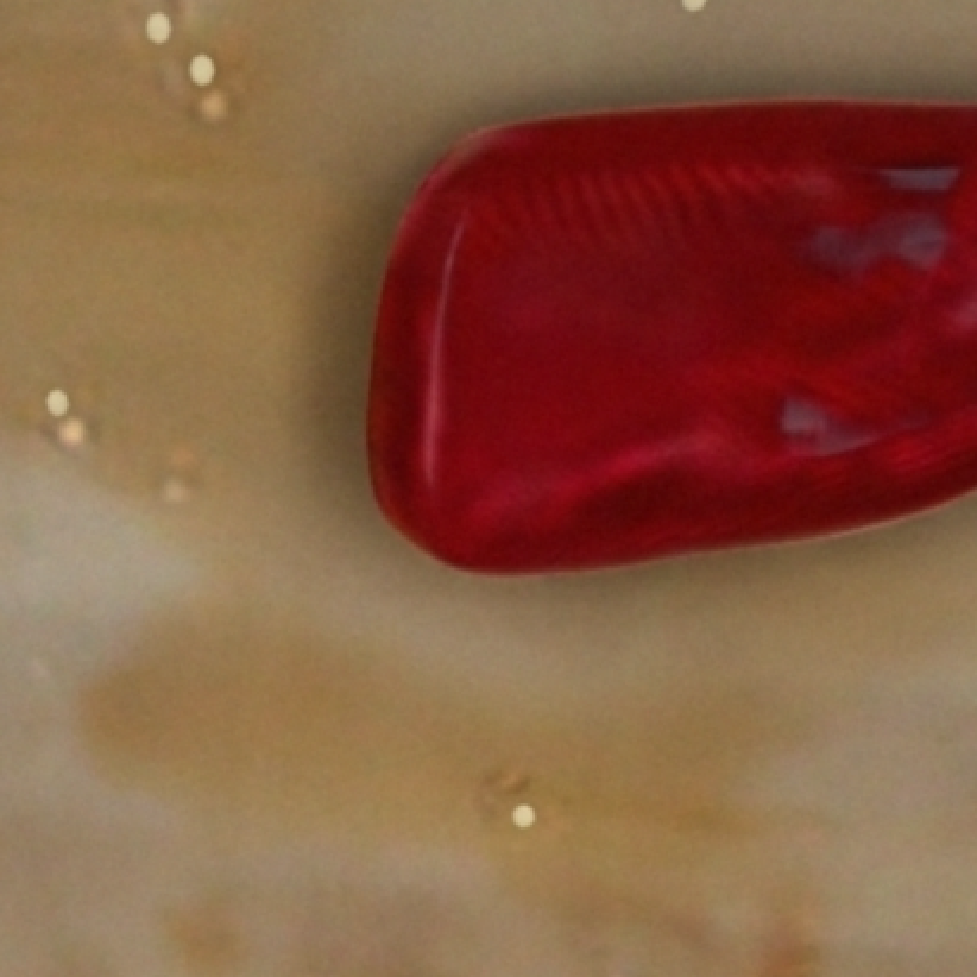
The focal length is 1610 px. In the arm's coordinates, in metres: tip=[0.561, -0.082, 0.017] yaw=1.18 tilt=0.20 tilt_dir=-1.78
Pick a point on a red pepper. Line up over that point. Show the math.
Red pepper: pixel (814, 386)
Going straight down, the gripper lands at: (425, 369)
Gap right in the image ≈ 0.045 m
Gap up in the image ≈ 0.001 m
Image right, in the arm's axes = (cos(yaw), sin(yaw)) = (cos(1.18), sin(1.18)) = (0.381, 0.925)
Image up, in the arm's axes = (-sin(yaw), cos(yaw)) = (-0.925, 0.381)
Move = gap right × image right + gap up × image up = 0.045 × (0.381, 0.925) + 0.001 × (-0.925, 0.381) = (0.016, 0.042) m
Target = tip + move = (0.561, -0.082) + (0.016, 0.042) = (0.577, -0.040) m
Distance to move = √(0.016² + 0.042²) = 0.045 m
Lined up already (within 0.02 m)? 0.045 ≥ 0.02, so no
